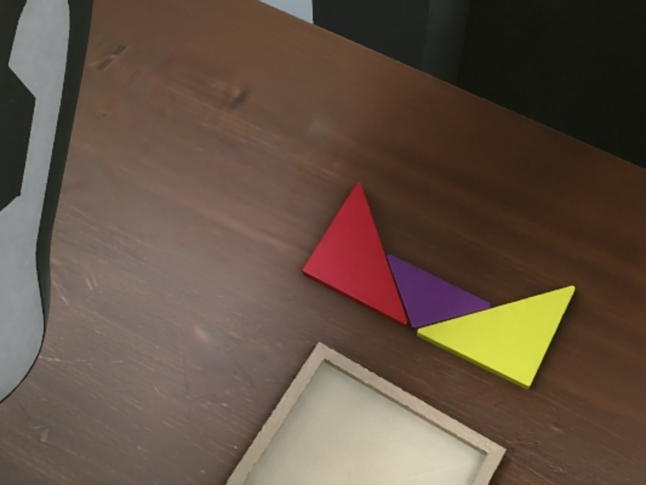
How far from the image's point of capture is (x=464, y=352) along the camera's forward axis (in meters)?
0.69

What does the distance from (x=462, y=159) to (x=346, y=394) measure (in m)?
0.23

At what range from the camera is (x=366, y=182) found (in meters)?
0.77

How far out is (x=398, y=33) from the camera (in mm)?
1000

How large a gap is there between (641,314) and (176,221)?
1.235 ft

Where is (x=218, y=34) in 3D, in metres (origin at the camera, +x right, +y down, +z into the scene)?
(-0.095, -0.189, 0.844)

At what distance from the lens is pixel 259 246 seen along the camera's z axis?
74.5cm

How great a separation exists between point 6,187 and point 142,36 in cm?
48.2

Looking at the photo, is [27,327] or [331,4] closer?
[27,327]

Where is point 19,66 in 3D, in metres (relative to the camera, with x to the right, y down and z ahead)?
(-0.120, -0.070, 0.370)

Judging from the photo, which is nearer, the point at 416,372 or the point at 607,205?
the point at 416,372

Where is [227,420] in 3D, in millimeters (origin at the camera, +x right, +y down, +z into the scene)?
(-70, 130, 680)

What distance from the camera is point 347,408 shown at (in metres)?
0.68

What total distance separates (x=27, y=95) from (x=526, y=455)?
1.458 feet

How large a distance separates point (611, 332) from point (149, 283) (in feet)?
1.18

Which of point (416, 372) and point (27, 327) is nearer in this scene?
point (27, 327)

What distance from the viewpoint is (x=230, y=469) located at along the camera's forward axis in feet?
2.18

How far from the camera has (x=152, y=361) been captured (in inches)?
27.65

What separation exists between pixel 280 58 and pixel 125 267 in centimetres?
23.8

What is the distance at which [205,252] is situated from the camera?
74.3 centimetres

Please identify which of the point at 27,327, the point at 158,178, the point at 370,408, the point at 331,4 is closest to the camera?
the point at 27,327

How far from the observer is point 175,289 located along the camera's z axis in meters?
0.73

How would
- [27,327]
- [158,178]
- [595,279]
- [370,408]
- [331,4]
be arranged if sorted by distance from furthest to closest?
[331,4] → [158,178] → [595,279] → [370,408] → [27,327]
